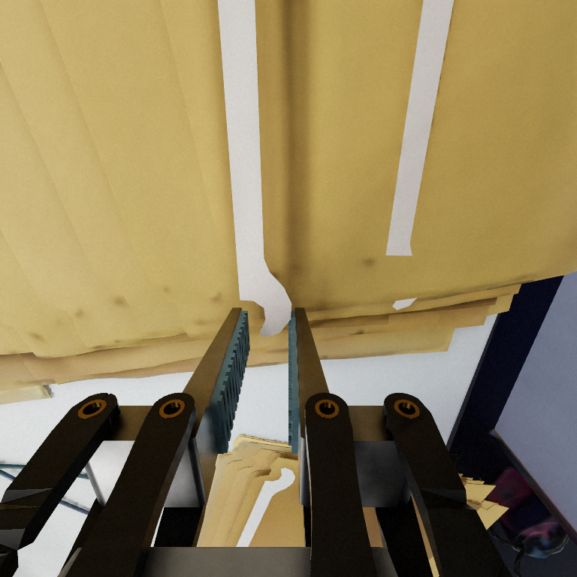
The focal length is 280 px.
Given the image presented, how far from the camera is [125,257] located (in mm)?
138

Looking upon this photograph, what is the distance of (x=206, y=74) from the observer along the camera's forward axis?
0.11 m

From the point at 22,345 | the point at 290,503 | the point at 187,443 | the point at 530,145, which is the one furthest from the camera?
the point at 290,503

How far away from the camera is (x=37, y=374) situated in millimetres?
173

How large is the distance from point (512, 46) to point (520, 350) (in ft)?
4.95

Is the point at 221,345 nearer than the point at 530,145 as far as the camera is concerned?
Yes

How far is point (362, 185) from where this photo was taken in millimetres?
129

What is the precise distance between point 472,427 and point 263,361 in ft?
5.59

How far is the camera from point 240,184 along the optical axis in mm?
105

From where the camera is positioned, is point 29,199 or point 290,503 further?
point 290,503

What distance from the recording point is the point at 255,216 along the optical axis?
0.361ft

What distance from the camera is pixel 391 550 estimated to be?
0.225 ft

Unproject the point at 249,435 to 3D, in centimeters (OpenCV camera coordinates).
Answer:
(-3.1, 11.5, 21.9)

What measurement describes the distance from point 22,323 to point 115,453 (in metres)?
0.13

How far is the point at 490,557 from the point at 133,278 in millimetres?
155

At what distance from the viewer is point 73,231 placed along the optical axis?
133 mm

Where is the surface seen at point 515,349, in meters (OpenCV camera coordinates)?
(1.003, 0.270, 1.232)
